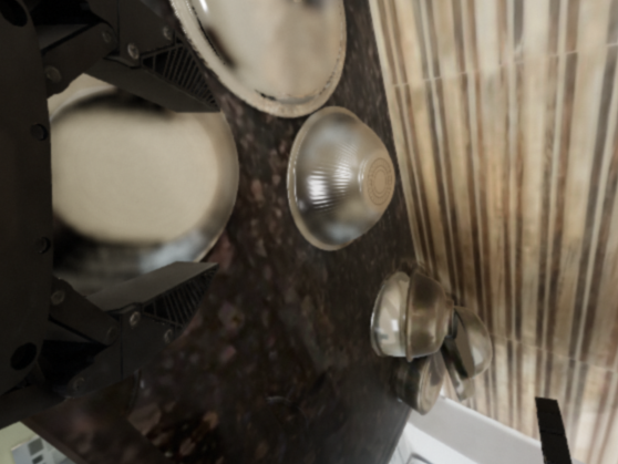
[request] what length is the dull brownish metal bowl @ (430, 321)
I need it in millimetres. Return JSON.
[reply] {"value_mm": 123}
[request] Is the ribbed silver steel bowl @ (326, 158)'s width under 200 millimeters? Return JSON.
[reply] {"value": true}
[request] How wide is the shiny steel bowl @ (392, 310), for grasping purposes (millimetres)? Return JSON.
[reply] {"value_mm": 53}
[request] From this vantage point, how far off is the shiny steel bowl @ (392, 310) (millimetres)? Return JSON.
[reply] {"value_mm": 483}
